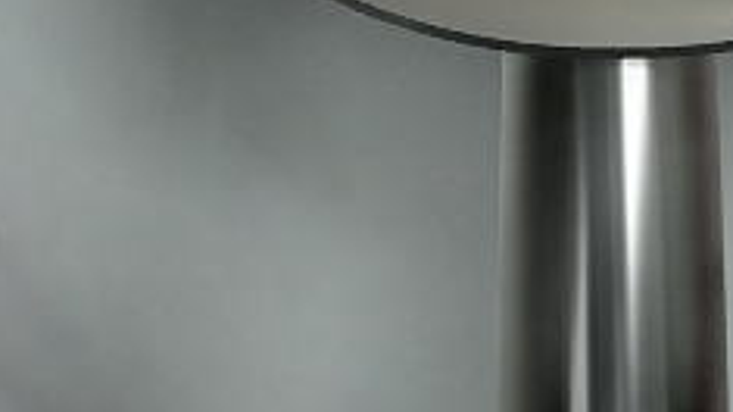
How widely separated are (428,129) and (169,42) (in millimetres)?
30

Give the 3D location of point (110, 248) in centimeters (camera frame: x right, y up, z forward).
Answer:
(-2.8, -0.4, 18.0)

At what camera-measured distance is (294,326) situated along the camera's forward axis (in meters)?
0.182

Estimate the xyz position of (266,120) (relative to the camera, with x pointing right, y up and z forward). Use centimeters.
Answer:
(-1.1, 0.9, 17.7)

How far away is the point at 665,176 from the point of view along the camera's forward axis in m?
0.117

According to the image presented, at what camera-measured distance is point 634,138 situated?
0.117 meters

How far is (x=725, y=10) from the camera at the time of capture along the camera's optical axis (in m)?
0.132

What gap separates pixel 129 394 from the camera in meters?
0.183

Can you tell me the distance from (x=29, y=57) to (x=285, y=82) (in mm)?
27

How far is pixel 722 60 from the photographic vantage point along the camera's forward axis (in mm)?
177

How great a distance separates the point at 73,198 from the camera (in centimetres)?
17.9

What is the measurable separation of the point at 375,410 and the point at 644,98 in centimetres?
7.6

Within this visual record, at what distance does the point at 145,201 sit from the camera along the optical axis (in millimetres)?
179

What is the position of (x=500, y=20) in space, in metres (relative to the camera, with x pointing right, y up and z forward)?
(0.011, 0.015, 0.131)

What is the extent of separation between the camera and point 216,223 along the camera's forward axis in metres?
0.179

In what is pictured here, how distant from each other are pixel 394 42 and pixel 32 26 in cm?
3.8
